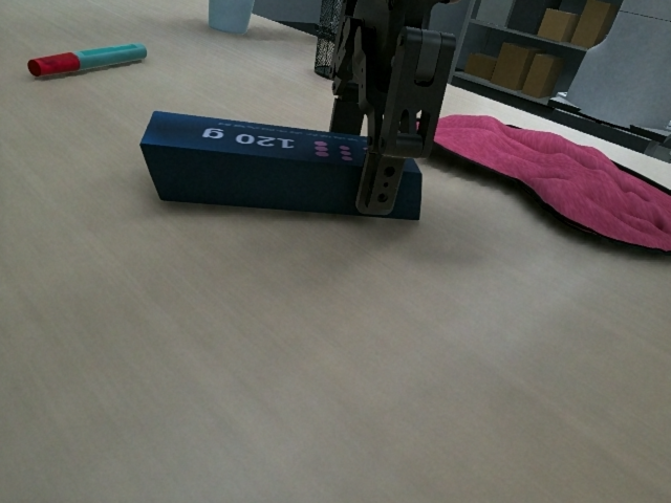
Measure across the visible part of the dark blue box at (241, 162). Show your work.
Real size: about 15.7 cm
Endpoints: (142, 154), (422, 177)
Apparent size = sqrt((422 - 142)^2 + (177 - 154)^2) = 281 px
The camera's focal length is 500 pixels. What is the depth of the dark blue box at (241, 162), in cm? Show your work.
Depth = focal length * real size / apparent size = 500 * 15.7 / 281 = 27.9 cm
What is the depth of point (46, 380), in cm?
16.3
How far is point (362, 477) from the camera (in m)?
0.154
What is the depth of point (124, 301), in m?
0.203
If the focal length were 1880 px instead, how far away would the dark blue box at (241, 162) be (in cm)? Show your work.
Depth = focal length * real size / apparent size = 1880 * 15.7 / 281 = 105.0 cm
